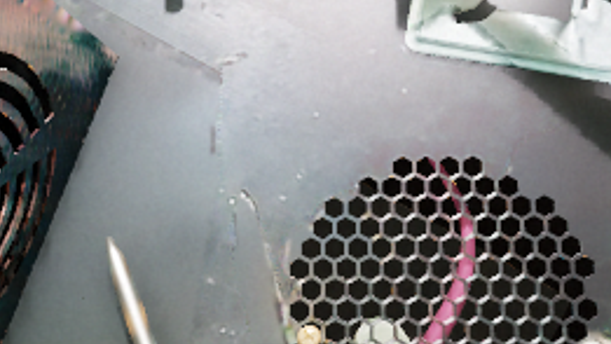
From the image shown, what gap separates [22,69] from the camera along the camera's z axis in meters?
0.165

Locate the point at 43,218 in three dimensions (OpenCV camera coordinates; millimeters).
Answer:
(-67, 12, 190)

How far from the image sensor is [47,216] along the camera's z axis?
0.192 metres

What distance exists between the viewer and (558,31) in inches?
7.48

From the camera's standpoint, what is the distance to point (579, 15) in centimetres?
19.0

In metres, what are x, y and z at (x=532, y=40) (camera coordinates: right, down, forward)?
(0.061, -0.035, 0.190)

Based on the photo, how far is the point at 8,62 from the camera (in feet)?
0.538

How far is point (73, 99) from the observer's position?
18.4 cm

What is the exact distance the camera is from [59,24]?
0.166 m

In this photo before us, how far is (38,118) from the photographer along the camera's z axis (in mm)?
171

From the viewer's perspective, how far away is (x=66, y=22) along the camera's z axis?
0.553 feet
